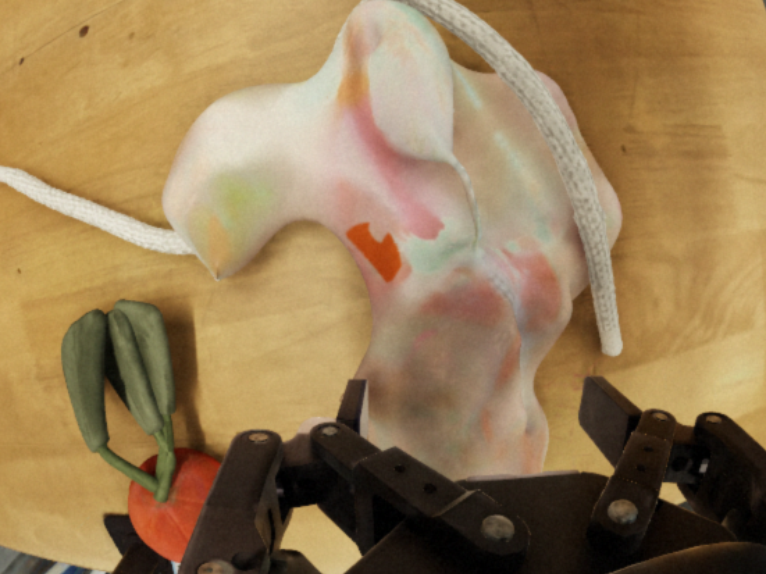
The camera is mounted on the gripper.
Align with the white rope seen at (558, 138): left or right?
right
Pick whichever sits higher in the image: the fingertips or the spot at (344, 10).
the spot at (344, 10)
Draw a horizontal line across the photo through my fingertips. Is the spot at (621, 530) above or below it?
below
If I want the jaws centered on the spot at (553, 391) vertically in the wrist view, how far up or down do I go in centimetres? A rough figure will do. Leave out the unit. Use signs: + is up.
-4
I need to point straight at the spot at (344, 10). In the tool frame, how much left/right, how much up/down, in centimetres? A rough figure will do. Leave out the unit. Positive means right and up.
(-6, 19)
